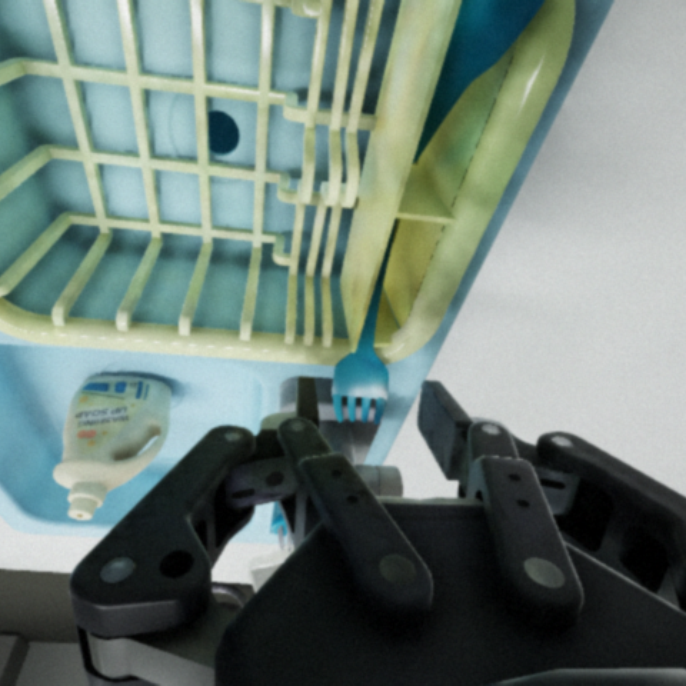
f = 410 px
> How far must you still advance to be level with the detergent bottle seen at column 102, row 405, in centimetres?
8.3 cm
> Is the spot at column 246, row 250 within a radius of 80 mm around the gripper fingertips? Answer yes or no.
no
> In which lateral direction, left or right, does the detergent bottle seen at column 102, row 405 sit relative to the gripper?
left
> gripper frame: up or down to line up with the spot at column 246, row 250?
up
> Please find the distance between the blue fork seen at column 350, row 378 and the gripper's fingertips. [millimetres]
10 mm
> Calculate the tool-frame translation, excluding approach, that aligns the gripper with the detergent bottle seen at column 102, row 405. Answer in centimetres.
15.2 cm to the left and 4.5 cm down
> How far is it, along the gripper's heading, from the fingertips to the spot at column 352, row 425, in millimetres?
19 mm
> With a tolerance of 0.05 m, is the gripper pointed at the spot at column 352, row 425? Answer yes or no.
yes
